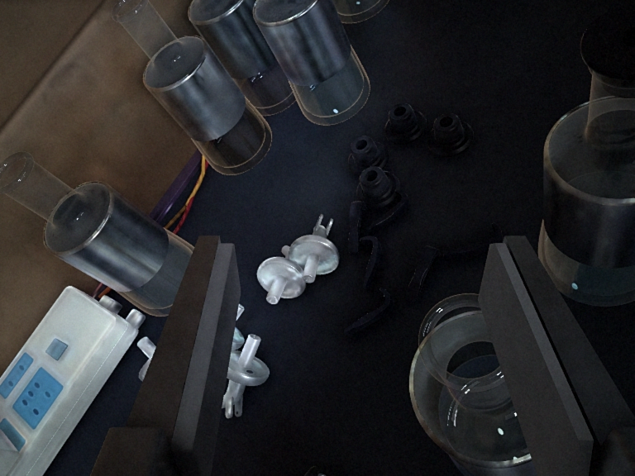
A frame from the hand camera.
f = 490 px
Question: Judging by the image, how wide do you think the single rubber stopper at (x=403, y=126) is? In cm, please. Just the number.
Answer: 2.9

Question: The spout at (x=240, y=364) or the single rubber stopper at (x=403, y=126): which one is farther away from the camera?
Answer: single rubber stopper

